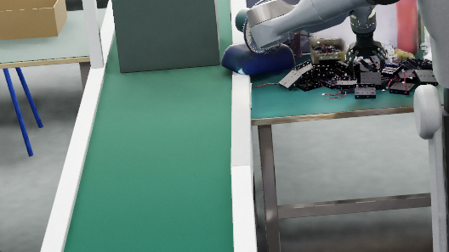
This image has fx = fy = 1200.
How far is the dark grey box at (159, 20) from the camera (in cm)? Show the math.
Physical size ≈ 33.5 cm
Edges: (114, 24), (217, 16)
Size in the image = √((217 − 114)² + (24 − 16)²) = 103 px
Depth = focal length × physical size / size in the image = 1200 × 33.5 / 103 = 390.3 cm
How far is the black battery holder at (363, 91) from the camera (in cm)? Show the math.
Physical size ≈ 6.3 cm
Edges: (354, 91), (375, 91)
Size in the image = 375 − 354 = 21 px
Depth = focal length × physical size / size in the image = 1200 × 6.3 / 21 = 360.0 cm
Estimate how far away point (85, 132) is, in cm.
345.8
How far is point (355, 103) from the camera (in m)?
3.584
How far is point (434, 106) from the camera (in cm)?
306.1
